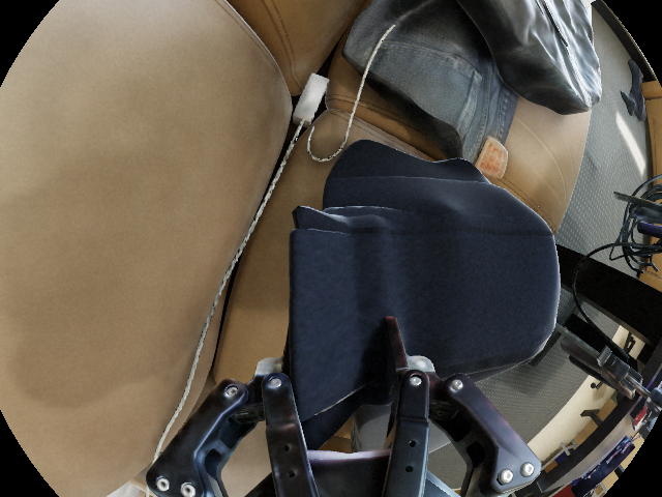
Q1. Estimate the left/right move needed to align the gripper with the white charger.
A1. left: 0.030 m

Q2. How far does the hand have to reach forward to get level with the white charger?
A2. ~0.275 m

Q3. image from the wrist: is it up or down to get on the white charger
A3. up

